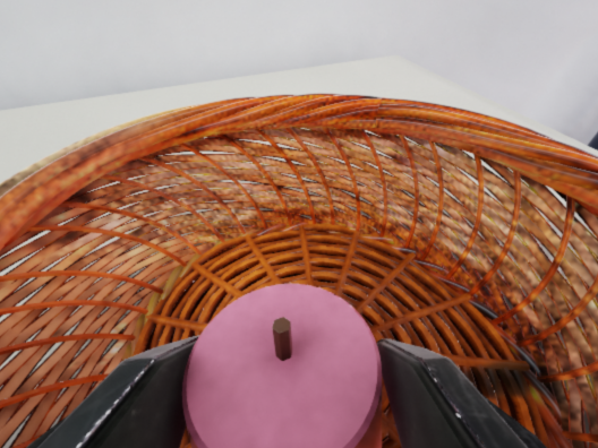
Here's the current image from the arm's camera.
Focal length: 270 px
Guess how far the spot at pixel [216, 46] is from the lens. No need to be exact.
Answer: about 39 centimetres
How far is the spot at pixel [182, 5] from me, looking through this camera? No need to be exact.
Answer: about 35 centimetres
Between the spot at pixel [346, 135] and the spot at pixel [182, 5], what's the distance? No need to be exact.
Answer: about 35 centimetres
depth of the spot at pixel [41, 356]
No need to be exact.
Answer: about 11 centimetres
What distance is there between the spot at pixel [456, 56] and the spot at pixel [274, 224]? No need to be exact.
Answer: about 56 centimetres
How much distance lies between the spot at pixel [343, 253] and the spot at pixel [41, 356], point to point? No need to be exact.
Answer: about 14 centimetres
